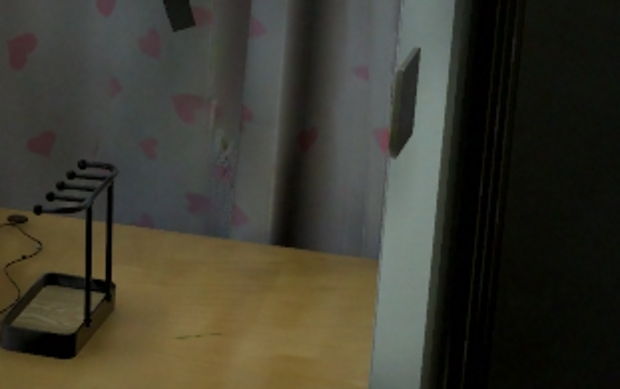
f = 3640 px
Straight-line distance, the black jewelry stand located at [64, 328] to the wall radiator located at [437, 382]: 0.5 meters.
The camera's distance to the wall radiator located at [437, 382] comes out to 4.4 meters.
The black jewelry stand located at [64, 328] appears at a camera distance of 4.5 meters.
Along the camera's viewing axis, the spot at pixel [168, 54] is 4.9 meters out.
Measured in 3D, the distance from the spot at pixel [232, 44] to the spot at pixel [184, 296] is 0.4 meters.
The spot at pixel [166, 176] lies at roughly 4.9 meters from the camera.
From the lens, the spot at pixel [284, 0] is about 4.8 meters away.
The camera's distance to the spot at pixel [232, 44] comes out to 4.9 meters.
